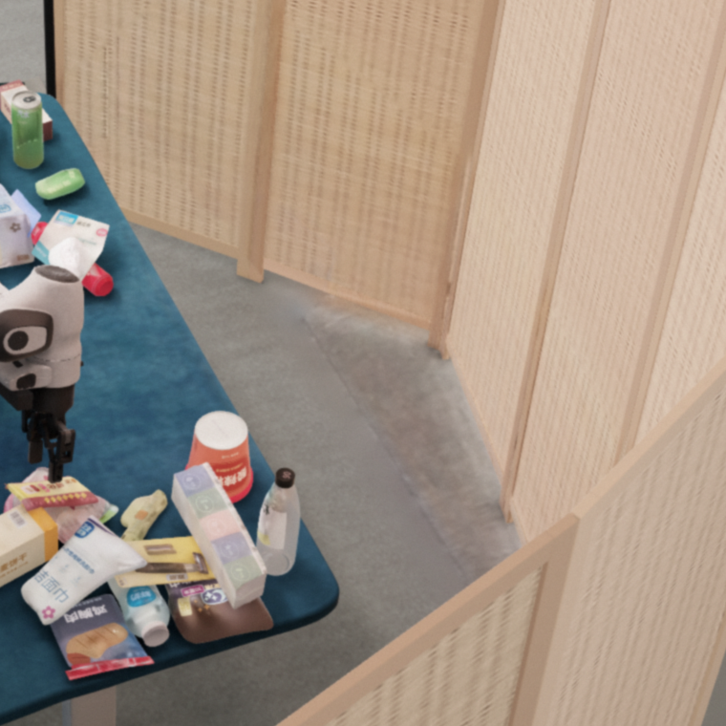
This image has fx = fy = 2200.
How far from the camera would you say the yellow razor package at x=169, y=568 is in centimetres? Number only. 340
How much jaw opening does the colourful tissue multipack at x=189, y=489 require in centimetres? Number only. 8
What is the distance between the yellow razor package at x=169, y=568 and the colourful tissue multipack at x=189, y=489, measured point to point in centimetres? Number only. 14
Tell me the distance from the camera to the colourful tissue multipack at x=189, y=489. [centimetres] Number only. 346
